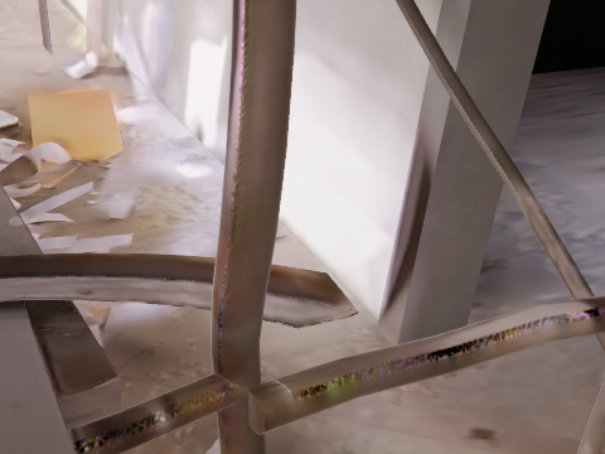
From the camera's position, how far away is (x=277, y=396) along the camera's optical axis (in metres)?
0.694

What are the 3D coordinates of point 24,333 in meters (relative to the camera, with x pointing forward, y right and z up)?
(0.708, -0.214, -0.082)

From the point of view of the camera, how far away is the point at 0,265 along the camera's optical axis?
2.495 ft

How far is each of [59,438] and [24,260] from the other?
7.96 inches

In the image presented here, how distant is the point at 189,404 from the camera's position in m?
0.669

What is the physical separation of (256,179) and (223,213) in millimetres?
39

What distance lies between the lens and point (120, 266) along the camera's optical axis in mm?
769

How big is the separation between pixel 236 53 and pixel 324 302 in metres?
0.274

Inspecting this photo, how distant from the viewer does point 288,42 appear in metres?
0.570

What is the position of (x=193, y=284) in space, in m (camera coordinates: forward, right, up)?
(0.767, -0.091, -0.048)

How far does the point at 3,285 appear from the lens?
743 mm

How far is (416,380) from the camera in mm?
777

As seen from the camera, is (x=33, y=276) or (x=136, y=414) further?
(x=33, y=276)

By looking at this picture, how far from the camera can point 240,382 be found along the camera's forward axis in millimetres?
686

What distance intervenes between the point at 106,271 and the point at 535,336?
380 millimetres

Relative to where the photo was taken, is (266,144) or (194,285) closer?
(266,144)

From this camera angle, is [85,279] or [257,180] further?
[85,279]
